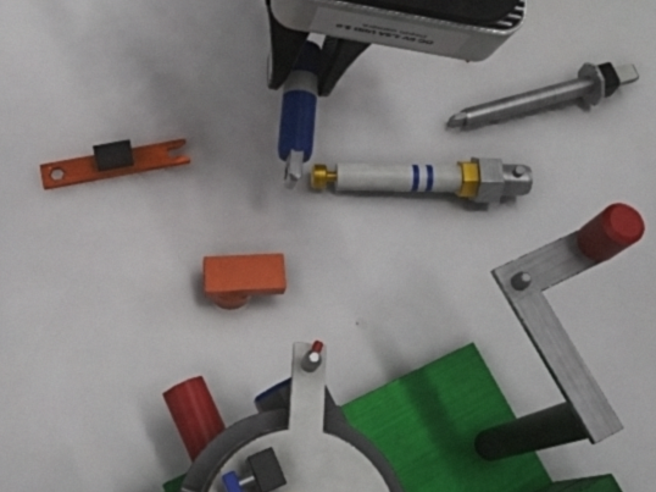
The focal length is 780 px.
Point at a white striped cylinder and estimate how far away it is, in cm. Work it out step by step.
Location: (485, 178)
Edge pixels: (312, 170), (532, 182)
Apparent size = √((532 − 312)² + (182 − 170)²) = 220 px
True size ≈ 11.0 cm
Depth = focal length × true size / apparent size = 780 × 11.0 / 220 = 39.0 cm
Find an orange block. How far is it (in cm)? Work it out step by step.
Location: (223, 286)
Edge pixels: (203, 284), (285, 279)
Apparent size = √((285 − 203)² + (284 − 279)²) = 82 px
True size ≈ 3.7 cm
Depth = focal length × true size / apparent size = 780 × 3.7 / 82 = 35.2 cm
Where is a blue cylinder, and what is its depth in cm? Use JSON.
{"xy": [299, 115], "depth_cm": 35.2}
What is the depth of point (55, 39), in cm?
41.6
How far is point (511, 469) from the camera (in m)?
0.350
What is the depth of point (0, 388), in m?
0.352
